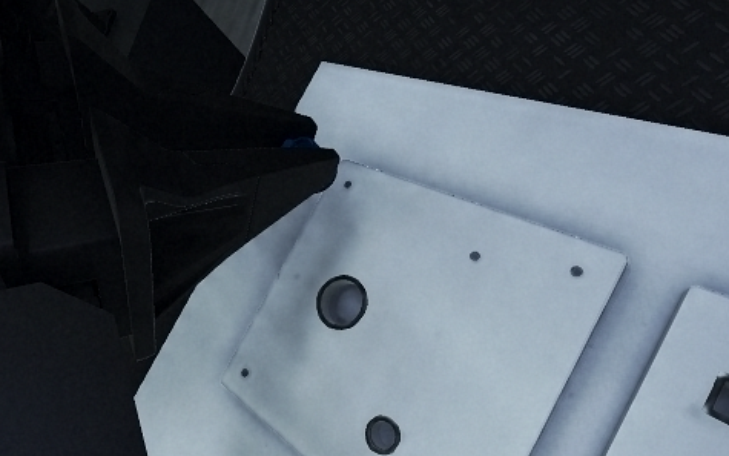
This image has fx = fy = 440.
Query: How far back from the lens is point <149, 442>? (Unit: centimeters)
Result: 19.1 centimeters.
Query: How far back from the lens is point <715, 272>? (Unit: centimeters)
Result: 14.2 centimeters.
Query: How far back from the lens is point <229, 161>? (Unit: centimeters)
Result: 10.8 centimeters.
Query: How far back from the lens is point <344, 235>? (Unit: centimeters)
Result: 18.1 centimeters.
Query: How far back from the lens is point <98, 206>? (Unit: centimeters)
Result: 7.6 centimeters.
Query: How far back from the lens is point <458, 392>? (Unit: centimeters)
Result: 14.6 centimeters.
